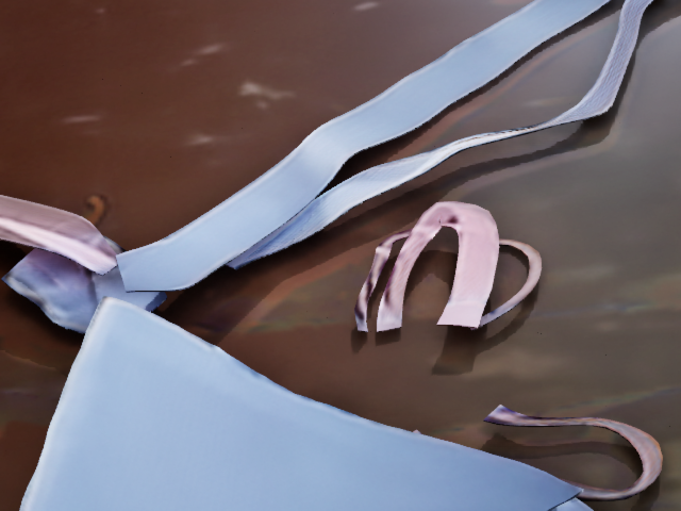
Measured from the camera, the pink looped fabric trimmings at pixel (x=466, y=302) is 358 millimeters away.
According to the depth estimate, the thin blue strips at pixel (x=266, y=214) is 374 millimeters from the camera.
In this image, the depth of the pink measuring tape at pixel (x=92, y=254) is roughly 364 millimeters.
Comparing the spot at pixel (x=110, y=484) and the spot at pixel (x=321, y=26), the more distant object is the spot at pixel (x=321, y=26).
